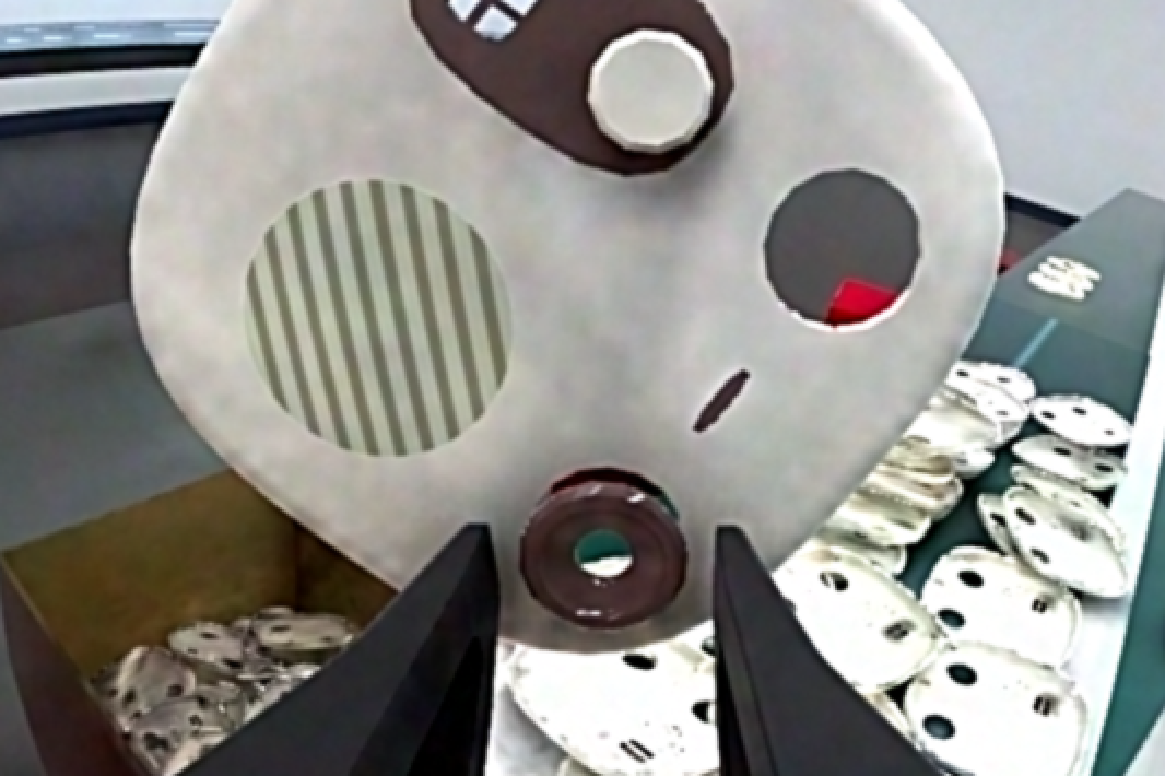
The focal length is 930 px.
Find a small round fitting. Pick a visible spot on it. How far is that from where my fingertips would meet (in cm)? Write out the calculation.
Where the fingertips would meet: pixel (604, 557), depth ≈ 12.0 cm
Small round fitting: pixel (556, 584), depth ≈ 11.5 cm
Forward = object depth − fingertip depth = 11.5 − 12.0 = -0.5 cm
Right of the fingertips ≈ -0.6 cm
Down from the fingertips ≈ 0.3 cm
Distance = √(forward² + right² + down²) = √((-0.5)² + (-0.6)² + 0.3²) = 0.8 cm
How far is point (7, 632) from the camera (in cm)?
72.9
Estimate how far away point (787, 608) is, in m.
0.093
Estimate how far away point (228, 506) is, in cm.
91.9
